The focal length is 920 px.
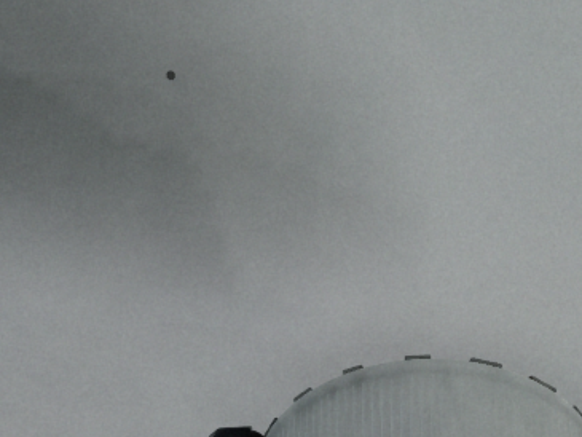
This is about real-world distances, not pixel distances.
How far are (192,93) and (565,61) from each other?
0.165 ft

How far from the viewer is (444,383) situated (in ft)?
0.310

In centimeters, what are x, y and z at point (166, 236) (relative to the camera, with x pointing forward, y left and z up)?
(13.8, 1.8, -0.3)

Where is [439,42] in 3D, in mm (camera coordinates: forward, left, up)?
(120, -19, 23)

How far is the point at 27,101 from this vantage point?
0.427 ft

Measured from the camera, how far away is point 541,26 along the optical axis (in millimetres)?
117

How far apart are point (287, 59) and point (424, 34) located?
1.8cm

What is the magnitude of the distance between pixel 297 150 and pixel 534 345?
0.049 meters

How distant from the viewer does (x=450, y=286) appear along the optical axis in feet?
0.450

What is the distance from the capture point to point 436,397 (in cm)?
9.3

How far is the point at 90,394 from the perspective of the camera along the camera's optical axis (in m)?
0.154

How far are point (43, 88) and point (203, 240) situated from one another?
3.0 cm

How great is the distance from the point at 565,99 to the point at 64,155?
0.229 feet

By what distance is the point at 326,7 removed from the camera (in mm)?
119

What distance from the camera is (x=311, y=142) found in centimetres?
12.8

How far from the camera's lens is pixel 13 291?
0.146 m

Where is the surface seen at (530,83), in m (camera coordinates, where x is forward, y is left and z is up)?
(0.121, -0.032, 0.018)
